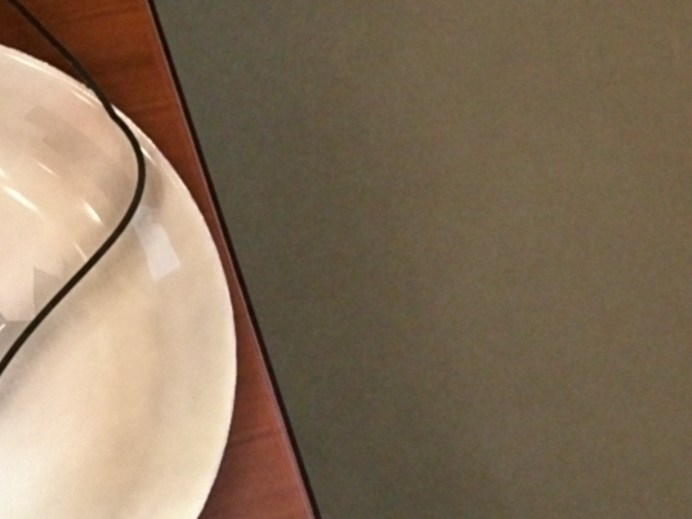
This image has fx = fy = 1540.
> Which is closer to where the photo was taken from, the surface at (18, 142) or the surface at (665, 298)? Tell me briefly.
Looks like the surface at (18, 142).
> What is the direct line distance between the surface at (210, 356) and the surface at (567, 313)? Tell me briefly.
About 0.99m apart.
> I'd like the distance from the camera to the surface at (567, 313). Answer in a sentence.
It's 1.45m away.
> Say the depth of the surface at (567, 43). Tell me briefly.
Approximately 1.57m.
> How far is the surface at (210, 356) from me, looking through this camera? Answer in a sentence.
The depth is 0.50m.
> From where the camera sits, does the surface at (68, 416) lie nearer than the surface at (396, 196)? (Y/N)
Y
